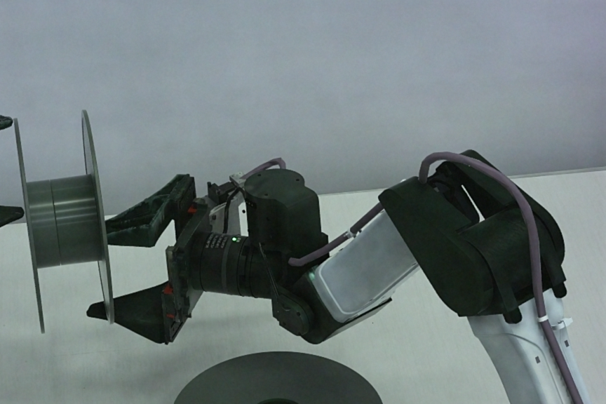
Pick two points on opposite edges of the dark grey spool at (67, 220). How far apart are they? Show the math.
Physical size: about 6.8 cm
Opposite edges: (26, 226), (104, 216)
Apparent size = sqrt((104 - 26)^2 + (226 - 216)^2) = 79 px
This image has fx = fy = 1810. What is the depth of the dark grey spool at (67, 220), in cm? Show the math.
Distance = focal length * physical size / apparent size = 1810 * 6.8 / 79 = 155.8 cm
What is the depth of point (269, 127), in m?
2.117
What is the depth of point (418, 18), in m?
2.063
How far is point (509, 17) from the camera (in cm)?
207.6
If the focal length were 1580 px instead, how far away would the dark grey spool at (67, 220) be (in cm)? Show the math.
Distance = focal length * physical size / apparent size = 1580 * 6.8 / 79 = 136.0 cm
